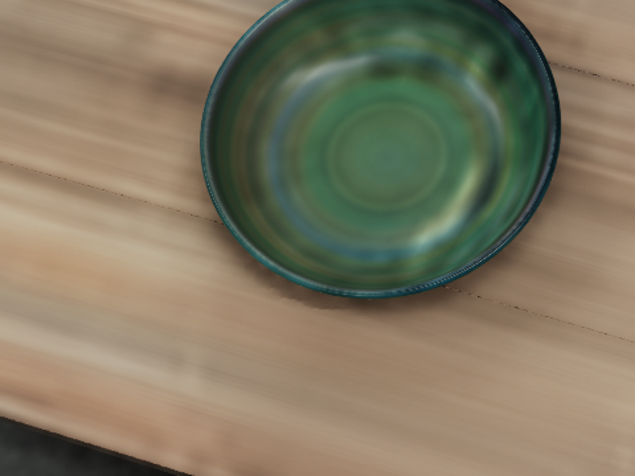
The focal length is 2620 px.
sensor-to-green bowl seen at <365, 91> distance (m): 1.5
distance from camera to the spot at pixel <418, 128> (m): 1.5
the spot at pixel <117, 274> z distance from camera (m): 1.5
